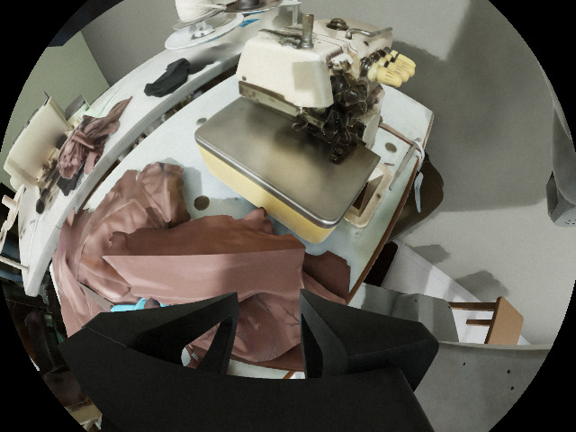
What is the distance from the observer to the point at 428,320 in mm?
499

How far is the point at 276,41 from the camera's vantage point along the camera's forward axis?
0.441 feet

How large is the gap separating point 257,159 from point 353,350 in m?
0.200

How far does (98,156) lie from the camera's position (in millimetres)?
340

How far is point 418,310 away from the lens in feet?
1.758

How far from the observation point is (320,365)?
66 millimetres

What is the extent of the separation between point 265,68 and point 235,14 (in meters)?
0.169

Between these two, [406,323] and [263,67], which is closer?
[406,323]

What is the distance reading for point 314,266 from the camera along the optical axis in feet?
0.811

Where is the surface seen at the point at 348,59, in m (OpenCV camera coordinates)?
(0.054, -0.140, 0.138)

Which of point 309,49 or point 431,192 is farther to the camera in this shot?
point 431,192

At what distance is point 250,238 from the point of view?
0.207m

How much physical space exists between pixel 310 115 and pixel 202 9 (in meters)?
0.214

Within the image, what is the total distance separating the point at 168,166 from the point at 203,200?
0.101 m

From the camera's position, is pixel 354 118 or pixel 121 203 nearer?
pixel 354 118

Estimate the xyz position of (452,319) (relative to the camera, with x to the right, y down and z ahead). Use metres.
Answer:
(0.599, 0.379, 0.499)

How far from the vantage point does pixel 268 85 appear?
177 millimetres

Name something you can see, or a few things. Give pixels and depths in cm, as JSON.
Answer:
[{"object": "thread stand", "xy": [211, 22], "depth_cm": 19.3}, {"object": "brown wooden stool", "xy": [499, 305], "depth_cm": 45.4}, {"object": "cream overlock sewing machine", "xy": [274, 75], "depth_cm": 16.2}]
